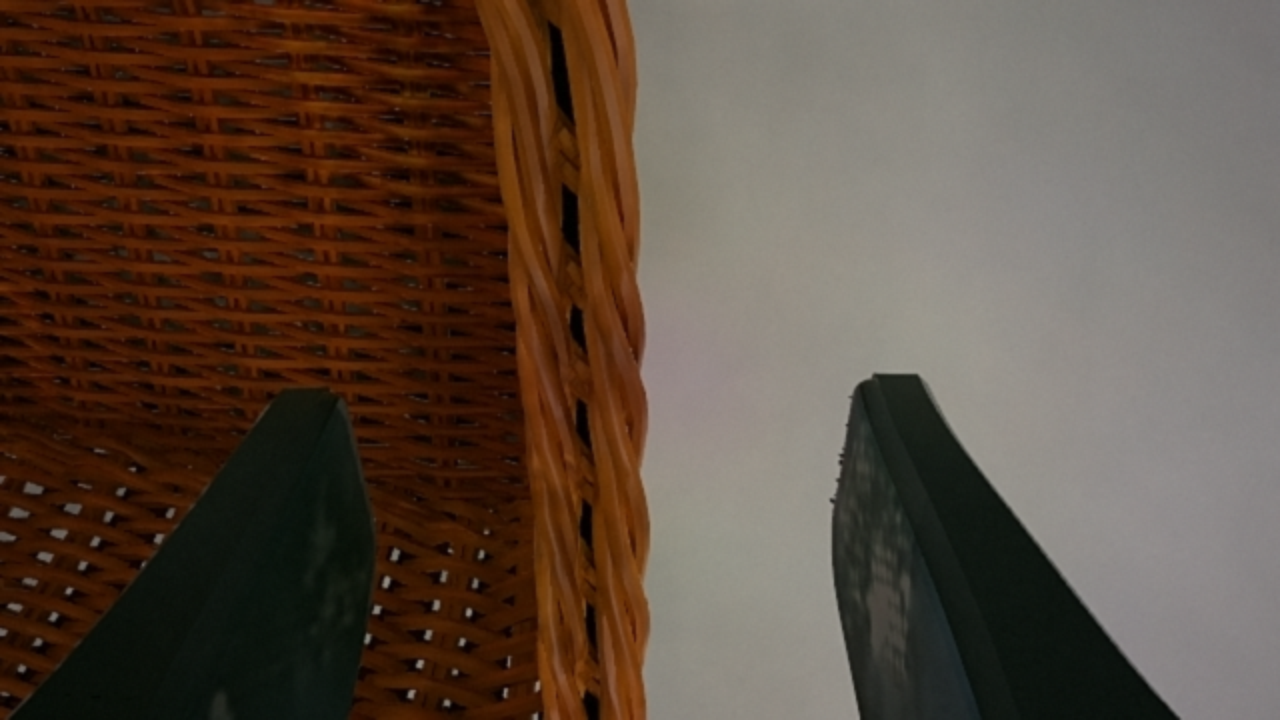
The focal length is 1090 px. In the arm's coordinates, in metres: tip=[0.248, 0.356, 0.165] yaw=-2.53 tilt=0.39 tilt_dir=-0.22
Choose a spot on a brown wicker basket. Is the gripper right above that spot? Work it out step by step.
Brown wicker basket: at (555, 507)
Spot straight below the gripper: (779, 131)
Gap right in the picture ≈ -0.011 m
Gap up in the picture ≈ -0.021 m
Picture right, in the arm's axes = (cos(yaw), sin(yaw)) = (cos(-2.53), sin(-2.53)) = (-0.819, -0.574)
Picture up, in the arm's axes = (-sin(yaw), cos(yaw)) = (0.574, -0.819)
Move = gap right × picture right + gap up × picture up = -0.011 × (-0.819, -0.574) + (-0.021) × (0.574, -0.819) = (-0.003, 0.024) m
Goal = tip + move = (0.248, 0.356) + (-0.003, 0.024) = (0.245, 0.380) m
Length of the move = √((-0.003)² + 0.024²) = 0.024 m
Lined up (within 0.02 m)? 0.024 ≥ 0.02, so no
